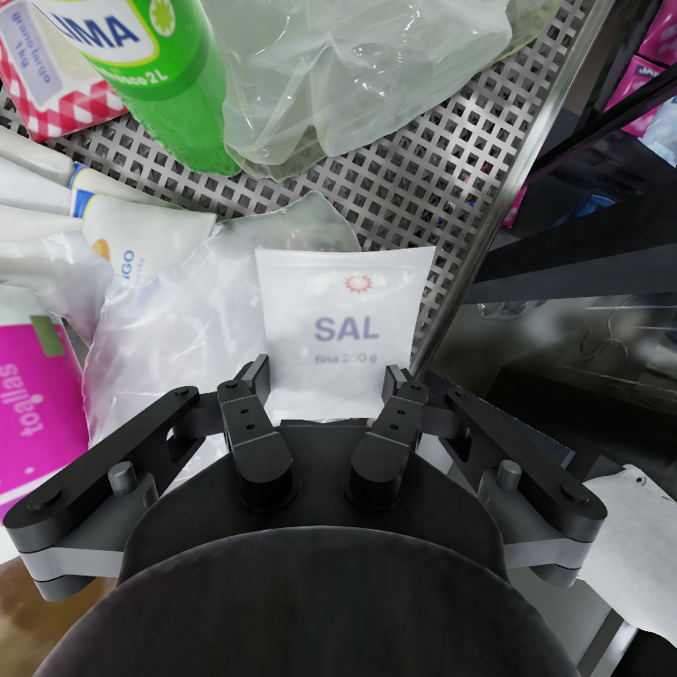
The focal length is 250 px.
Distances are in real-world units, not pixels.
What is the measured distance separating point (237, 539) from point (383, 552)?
16mm

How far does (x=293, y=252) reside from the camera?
14.3 centimetres

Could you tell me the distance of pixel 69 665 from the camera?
0.022 m

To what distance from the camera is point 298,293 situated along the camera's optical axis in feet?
0.434

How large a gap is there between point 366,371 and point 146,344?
201 mm

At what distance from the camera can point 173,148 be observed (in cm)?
23.6

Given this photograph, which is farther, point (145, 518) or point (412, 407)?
point (412, 407)

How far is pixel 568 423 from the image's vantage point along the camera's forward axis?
2.941 feet

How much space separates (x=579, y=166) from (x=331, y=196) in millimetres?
1400

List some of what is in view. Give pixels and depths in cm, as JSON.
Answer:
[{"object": "white flour bag", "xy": [150, 234], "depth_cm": 22.3}, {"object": "small white salt bag", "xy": [368, 325], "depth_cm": 13.1}]

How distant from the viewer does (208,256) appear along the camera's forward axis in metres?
0.246

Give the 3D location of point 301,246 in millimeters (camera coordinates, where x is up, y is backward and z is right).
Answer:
(103, -273, -42)

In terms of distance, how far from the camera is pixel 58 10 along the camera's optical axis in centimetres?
13.0

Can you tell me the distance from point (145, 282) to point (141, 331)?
0.049 metres

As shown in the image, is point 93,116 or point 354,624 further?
point 93,116

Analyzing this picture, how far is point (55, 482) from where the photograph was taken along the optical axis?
0.060 metres

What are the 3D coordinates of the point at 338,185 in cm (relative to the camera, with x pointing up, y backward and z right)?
(19.7, -31.6, 0.1)

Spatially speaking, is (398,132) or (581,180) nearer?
(398,132)
